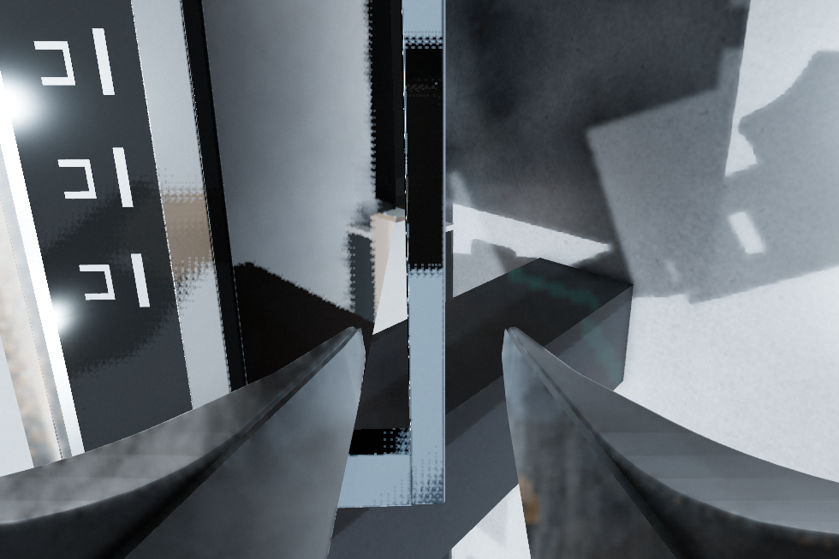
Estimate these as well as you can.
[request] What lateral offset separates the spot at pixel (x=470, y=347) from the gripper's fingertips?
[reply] right: 26 millimetres
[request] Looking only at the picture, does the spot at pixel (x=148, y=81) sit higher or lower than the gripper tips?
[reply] higher
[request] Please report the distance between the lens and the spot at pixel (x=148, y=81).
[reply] roughly 103 millimetres
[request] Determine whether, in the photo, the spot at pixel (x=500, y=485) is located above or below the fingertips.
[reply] below
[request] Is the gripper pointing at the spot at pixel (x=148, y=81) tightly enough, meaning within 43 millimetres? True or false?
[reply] false
